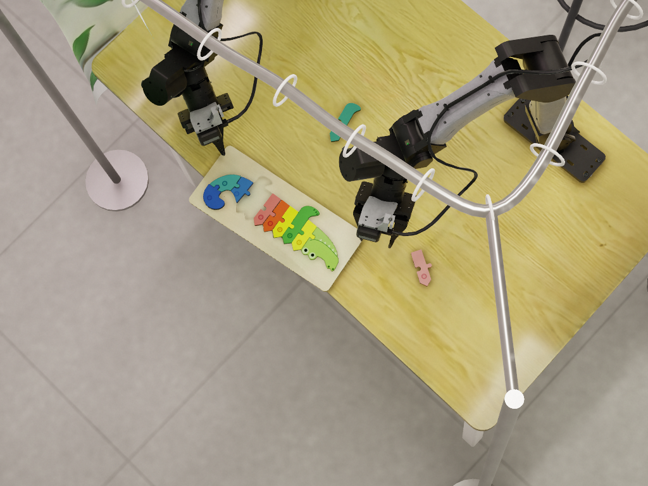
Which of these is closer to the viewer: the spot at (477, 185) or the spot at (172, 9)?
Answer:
The spot at (172, 9).
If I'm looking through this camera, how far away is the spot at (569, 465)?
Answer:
~3.1 m.
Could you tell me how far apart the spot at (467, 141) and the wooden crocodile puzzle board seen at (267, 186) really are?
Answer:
~0.4 m.
